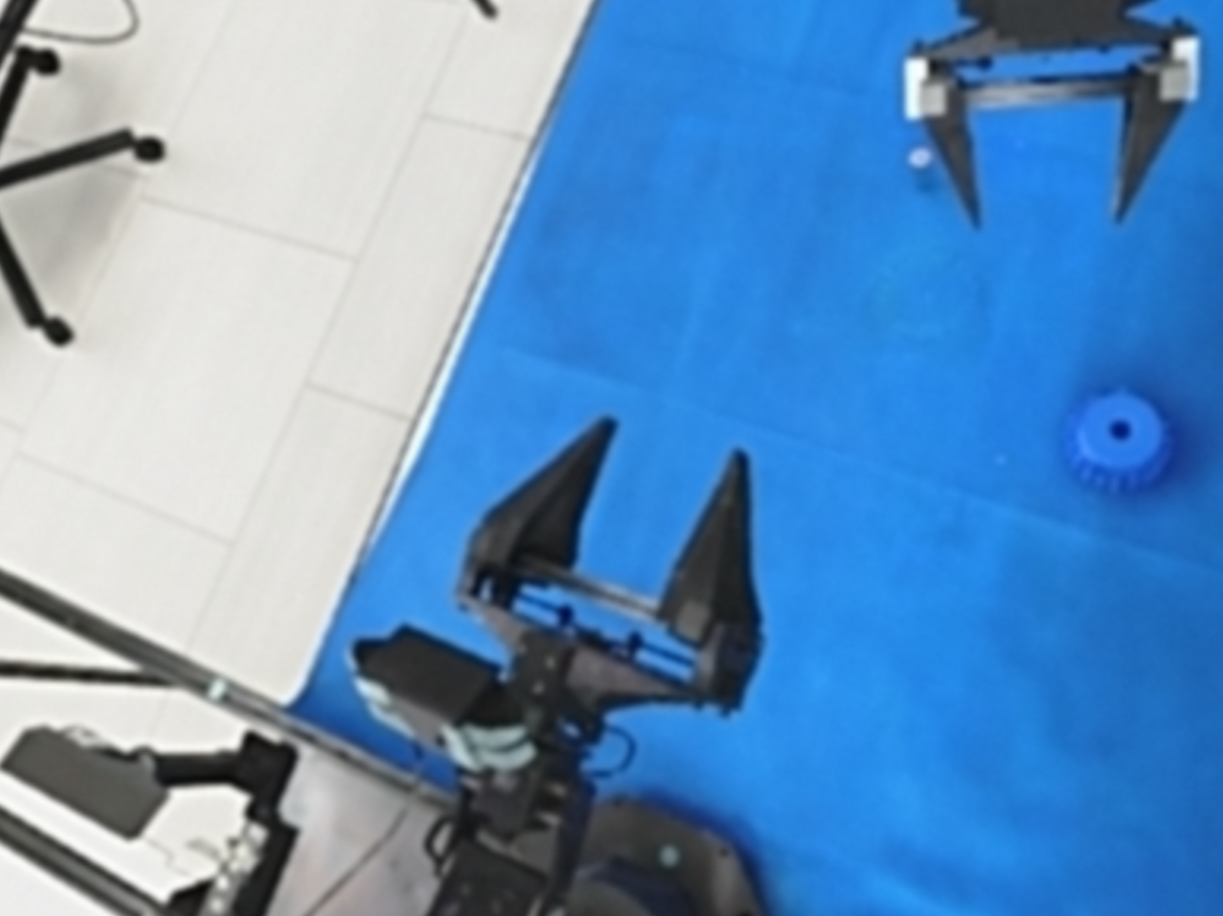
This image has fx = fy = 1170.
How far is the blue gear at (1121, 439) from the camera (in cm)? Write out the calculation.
True size ≈ 6.7 cm
Edges: (1071, 415), (1166, 462)
Size in pixels = √((1166 − 1071)² + (462 − 415)²) = 106 px
Depth = focal length × true size / size in pixels = 1170 × 6.7 / 106 = 74.0 cm
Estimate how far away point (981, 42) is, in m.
0.640
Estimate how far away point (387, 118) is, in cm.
202.9
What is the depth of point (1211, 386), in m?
0.804
